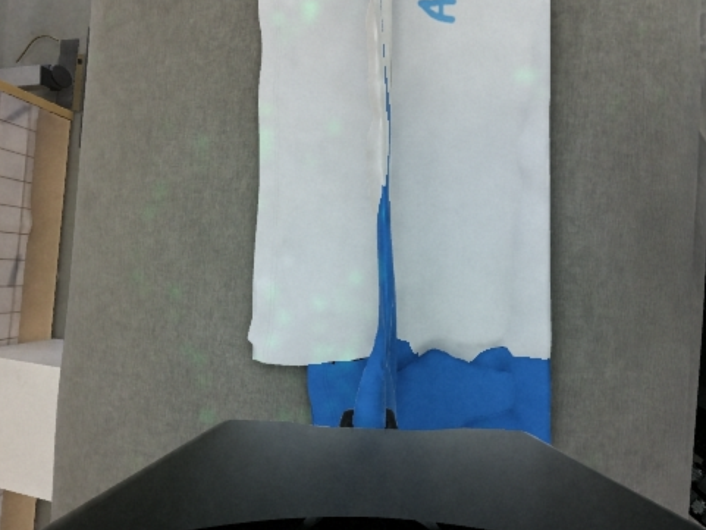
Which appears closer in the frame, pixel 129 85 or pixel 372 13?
pixel 372 13

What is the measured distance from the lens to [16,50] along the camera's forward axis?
847mm

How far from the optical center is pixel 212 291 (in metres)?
0.290

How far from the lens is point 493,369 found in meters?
0.230

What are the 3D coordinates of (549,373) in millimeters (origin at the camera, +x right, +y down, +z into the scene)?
(125, 69, 230)

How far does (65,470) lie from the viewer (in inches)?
13.90

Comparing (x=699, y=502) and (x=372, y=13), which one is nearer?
(x=372, y=13)

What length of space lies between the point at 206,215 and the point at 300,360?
134mm

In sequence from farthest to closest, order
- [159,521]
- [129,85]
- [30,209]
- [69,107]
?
[69,107], [30,209], [129,85], [159,521]

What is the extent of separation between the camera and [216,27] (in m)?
0.299

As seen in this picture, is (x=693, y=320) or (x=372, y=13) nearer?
(x=372, y=13)

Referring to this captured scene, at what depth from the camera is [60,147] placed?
787 millimetres

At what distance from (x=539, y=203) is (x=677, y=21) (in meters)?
0.165

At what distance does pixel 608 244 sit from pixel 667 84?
4.62 inches

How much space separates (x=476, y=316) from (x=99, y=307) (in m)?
0.315

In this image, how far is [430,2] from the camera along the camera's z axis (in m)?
0.230

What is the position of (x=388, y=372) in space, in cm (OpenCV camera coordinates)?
(1.5, 4.5, 15.5)

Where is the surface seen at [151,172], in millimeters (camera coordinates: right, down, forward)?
(-163, -75, 314)

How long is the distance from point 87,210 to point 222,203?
0.155 meters

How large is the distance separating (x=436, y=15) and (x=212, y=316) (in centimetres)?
25.8

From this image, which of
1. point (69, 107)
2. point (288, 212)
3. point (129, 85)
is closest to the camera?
point (288, 212)

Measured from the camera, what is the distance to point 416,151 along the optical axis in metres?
0.226

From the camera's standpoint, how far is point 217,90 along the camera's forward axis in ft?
0.970
